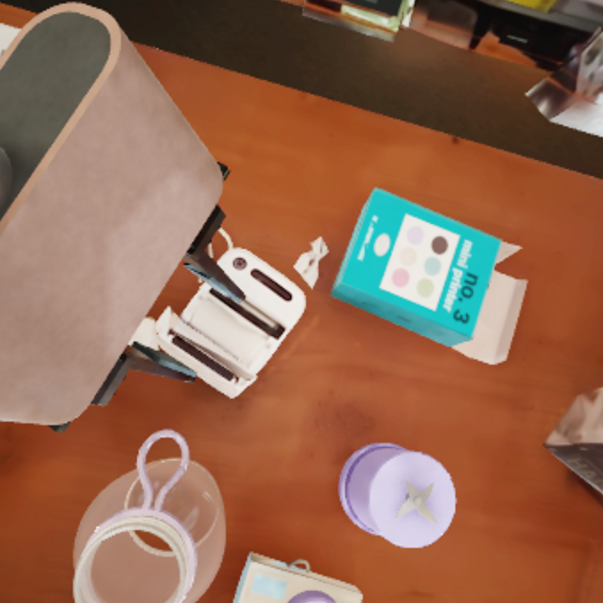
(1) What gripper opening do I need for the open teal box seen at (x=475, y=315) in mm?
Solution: 104 millimetres
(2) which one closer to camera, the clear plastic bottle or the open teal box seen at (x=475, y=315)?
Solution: the clear plastic bottle
